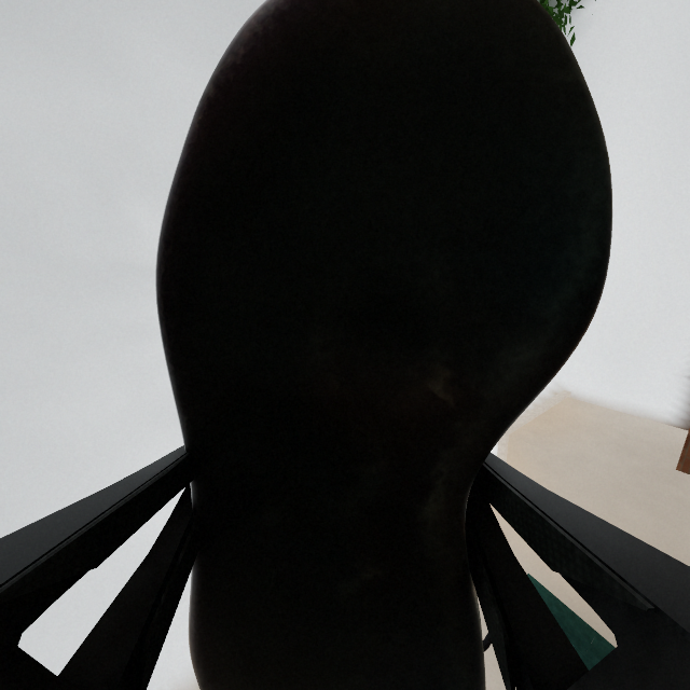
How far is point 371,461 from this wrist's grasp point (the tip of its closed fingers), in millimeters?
29

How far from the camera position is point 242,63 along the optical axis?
7.0cm

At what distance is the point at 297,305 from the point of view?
6.5cm

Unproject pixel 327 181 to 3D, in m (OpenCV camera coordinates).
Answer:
(-0.005, -0.042, 0.064)

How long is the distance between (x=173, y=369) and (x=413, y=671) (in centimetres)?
11.7

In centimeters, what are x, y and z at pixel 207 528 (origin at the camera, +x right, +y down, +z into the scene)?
(-4.3, 5.8, 7.7)

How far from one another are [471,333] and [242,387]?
62 millimetres

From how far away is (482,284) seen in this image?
59mm

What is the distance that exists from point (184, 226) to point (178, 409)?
0.052m

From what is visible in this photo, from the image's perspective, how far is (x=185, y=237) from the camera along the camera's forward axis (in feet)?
0.222

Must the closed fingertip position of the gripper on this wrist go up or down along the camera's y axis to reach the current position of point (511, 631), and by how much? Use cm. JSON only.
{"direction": "down", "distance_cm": 3.3}

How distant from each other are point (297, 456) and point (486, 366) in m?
0.056

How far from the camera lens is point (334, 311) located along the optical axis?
0.064m

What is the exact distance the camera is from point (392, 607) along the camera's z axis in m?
0.074

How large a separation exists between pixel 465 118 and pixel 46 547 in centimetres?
12.3

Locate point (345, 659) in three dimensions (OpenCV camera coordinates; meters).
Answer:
(0.000, 0.099, 0.078)

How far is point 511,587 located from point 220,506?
0.279 feet

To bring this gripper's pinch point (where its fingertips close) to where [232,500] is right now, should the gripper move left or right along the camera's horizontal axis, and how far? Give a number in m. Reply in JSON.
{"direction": "left", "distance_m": 0.030}

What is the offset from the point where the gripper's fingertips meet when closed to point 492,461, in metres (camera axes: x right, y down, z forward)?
(0.048, -0.004, -0.022)

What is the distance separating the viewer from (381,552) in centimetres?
7.2

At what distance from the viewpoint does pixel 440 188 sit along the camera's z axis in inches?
2.39

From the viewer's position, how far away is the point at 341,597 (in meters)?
0.075
